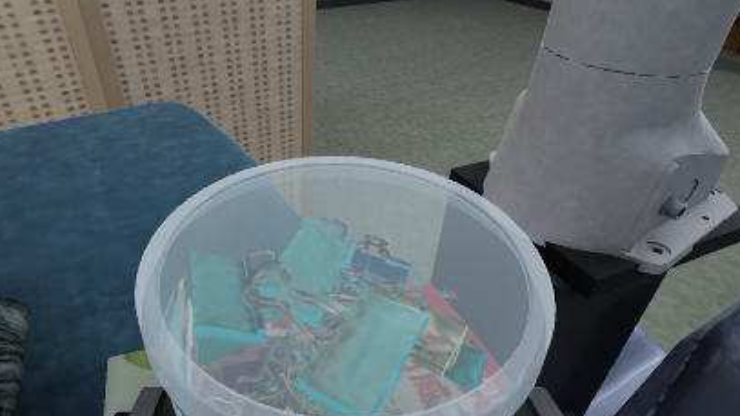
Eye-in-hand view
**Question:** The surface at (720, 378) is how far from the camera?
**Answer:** ~339 mm

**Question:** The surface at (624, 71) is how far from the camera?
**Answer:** ~331 mm

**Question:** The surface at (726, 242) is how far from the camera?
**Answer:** ~444 mm

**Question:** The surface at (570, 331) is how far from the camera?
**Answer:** ~435 mm

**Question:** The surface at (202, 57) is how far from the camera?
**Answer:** ~967 mm

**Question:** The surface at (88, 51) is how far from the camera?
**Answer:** ~830 mm

